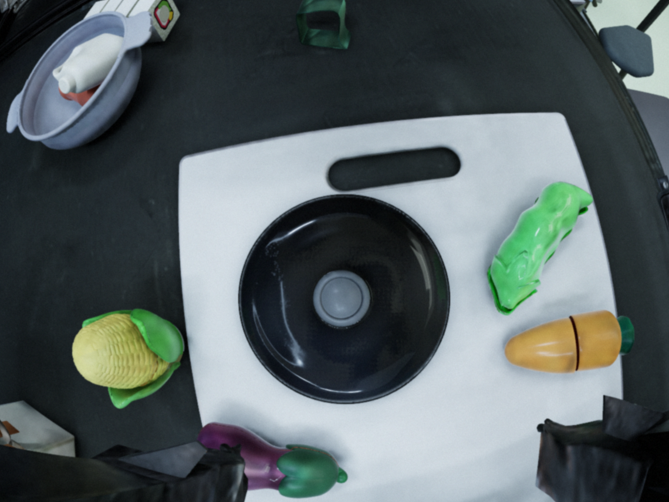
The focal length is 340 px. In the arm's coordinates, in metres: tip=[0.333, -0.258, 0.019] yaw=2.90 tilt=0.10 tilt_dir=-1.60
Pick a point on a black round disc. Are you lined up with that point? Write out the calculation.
Black round disc: at (340, 293)
Going straight down, the gripper lands at: (369, 367)
Gap right in the picture ~ -0.014 m
Gap up in the picture ~ 0.038 m
Picture right, in the arm's axes = (cos(yaw), sin(yaw)) = (cos(2.90), sin(2.90)) = (-0.971, 0.239)
Picture up, in the arm's axes = (-sin(yaw), cos(yaw)) = (-0.239, -0.971)
Move = gap right * picture right + gap up * picture up = -0.014 * (-0.971, 0.239) + 0.038 * (-0.239, -0.971) = (0.005, -0.040) m
New position = tip + move = (0.333, -0.258) + (0.005, -0.040) = (0.338, -0.298) m
Distance to move = sqrt(0.005**2 + (-0.040)**2) = 0.040 m
Lined up (within 0.02 m)? 0.040 >= 0.02, so no
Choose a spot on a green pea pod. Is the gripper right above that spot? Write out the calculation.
Green pea pod: at (537, 236)
Going straight down, the gripper lands at: (369, 367)
Gap right in the picture ~ 0.088 m
Gap up in the picture ~ 0.063 m
Picture right, in the arm's axes = (cos(yaw), sin(yaw)) = (cos(2.90), sin(2.90)) = (-0.971, 0.239)
Picture up, in the arm's axes = (-sin(yaw), cos(yaw)) = (-0.239, -0.971)
Move = gap right * picture right + gap up * picture up = 0.088 * (-0.971, 0.239) + 0.063 * (-0.239, -0.971) = (-0.101, -0.040) m
New position = tip + move = (0.333, -0.258) + (-0.101, -0.040) = (0.232, -0.298) m
Distance to move = sqrt((-0.101)**2 + (-0.040)**2) = 0.109 m
Lined up (within 0.02 m)? 0.109 >= 0.02, so no
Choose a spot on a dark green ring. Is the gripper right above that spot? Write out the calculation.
Dark green ring: at (340, 41)
Going straight down, the gripper lands at: (369, 367)
Gap right in the picture ~ -0.015 m
Gap up in the picture ~ 0.215 m
Picture right, in the arm's axes = (cos(yaw), sin(yaw)) = (cos(2.90), sin(2.90)) = (-0.971, 0.239)
Picture up, in the arm's axes = (-sin(yaw), cos(yaw)) = (-0.239, -0.971)
Move = gap right * picture right + gap up * picture up = -0.015 * (-0.971, 0.239) + 0.215 * (-0.239, -0.971) = (-0.037, -0.212) m
New position = tip + move = (0.333, -0.258) + (-0.037, -0.212) = (0.296, -0.470) m
Distance to move = sqrt((-0.037)**2 + (-0.212)**2) = 0.215 m
Lined up (within 0.02 m)? 0.215 >= 0.02, so no
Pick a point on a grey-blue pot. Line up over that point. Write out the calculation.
Grey-blue pot: at (30, 108)
Going straight down, the gripper lands at: (369, 367)
Gap right in the picture ~ -0.275 m
Gap up in the picture ~ 0.173 m
Picture right, in the arm's axes = (cos(yaw), sin(yaw)) = (cos(2.90), sin(2.90)) = (-0.971, 0.239)
Picture up, in the arm's axes = (-sin(yaw), cos(yaw)) = (-0.239, -0.971)
Move = gap right * picture right + gap up * picture up = -0.275 * (-0.971, 0.239) + 0.173 * (-0.239, -0.971) = (0.226, -0.234) m
New position = tip + move = (0.333, -0.258) + (0.226, -0.234) = (0.559, -0.492) m
Distance to move = sqrt(0.226**2 + (-0.234)**2) = 0.325 m
Lined up to begin with (within 0.02 m)? 0.325 >= 0.02, so no
